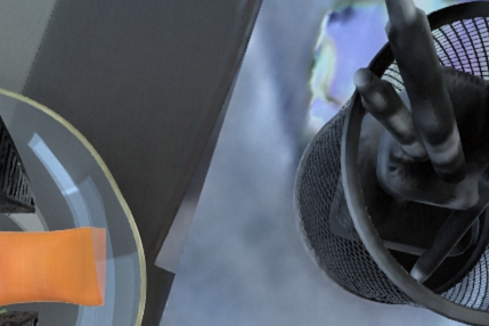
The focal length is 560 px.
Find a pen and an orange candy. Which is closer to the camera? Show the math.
Pen: pixel (428, 106), depth ≈ 15.5 cm
Orange candy: pixel (54, 267), depth ≈ 21.0 cm
Compare the depths: 15.5 < 21.0
Closer to the camera: pen
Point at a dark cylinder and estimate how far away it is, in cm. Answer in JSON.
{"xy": [382, 90], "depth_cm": 14.1}
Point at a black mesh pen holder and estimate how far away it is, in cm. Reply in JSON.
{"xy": [392, 196], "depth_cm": 21.2}
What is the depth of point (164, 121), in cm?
23.7
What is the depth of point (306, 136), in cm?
24.2
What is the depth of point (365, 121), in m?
0.214
